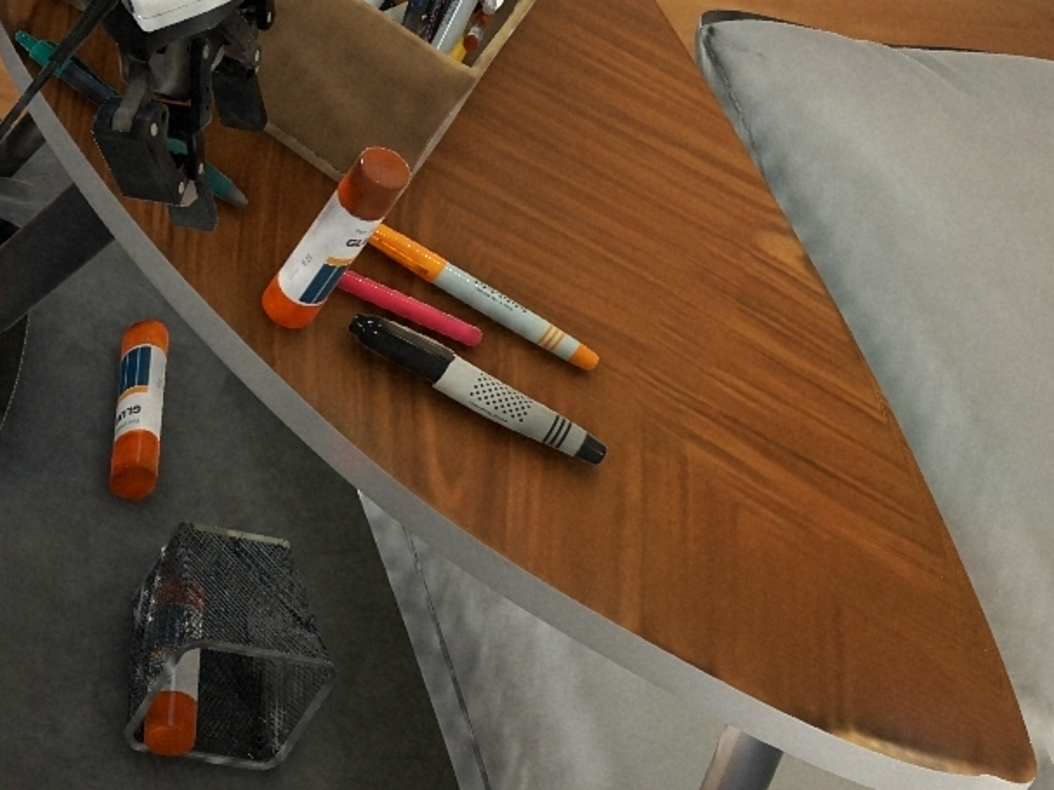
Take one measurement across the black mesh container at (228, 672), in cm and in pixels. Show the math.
Actual span ≈ 13.0 cm
Edges: (213, 763), (252, 533)
Span in the image = √((252 - 213)² + (763 - 533)²) = 233 px
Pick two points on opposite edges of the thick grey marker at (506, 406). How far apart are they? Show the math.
Actual span ≈ 8.6 cm
Edges: (445, 371), (601, 461)
Span in the image = √((601 - 445)² + (461 - 371)²) = 180 px
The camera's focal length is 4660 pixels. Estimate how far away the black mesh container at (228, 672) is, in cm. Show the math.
Depth = focal length × actual span / span in the image = 4660 × 13.0 / 233 = 260.0 cm
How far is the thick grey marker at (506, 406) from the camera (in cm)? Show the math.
Depth = focal length × actual span / span in the image = 4660 × 8.6 / 180 = 222.6 cm
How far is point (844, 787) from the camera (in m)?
2.621
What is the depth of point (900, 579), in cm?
225.5
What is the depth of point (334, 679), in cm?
255.9
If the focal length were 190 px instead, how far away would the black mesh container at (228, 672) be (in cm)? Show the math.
Depth = focal length × actual span / span in the image = 190 × 13.0 / 233 = 10.6 cm
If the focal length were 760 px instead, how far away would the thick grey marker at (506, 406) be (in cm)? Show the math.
Depth = focal length × actual span / span in the image = 760 × 8.6 / 180 = 36.3 cm
